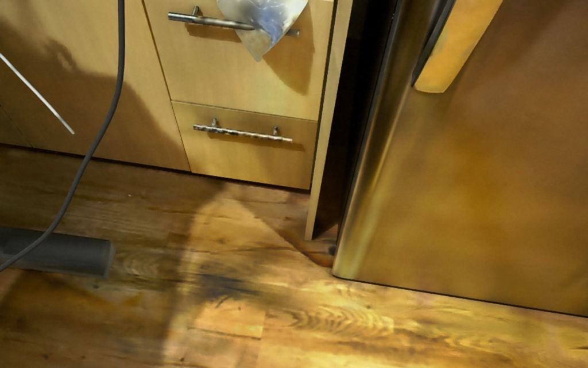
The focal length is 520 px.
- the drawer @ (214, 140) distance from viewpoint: 1.14 metres
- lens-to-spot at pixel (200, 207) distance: 1.36 metres
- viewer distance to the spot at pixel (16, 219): 1.33 metres
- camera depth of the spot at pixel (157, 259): 1.29 metres
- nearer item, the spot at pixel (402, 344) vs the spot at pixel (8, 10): the spot at pixel (8, 10)
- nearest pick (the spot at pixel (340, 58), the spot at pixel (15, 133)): the spot at pixel (340, 58)
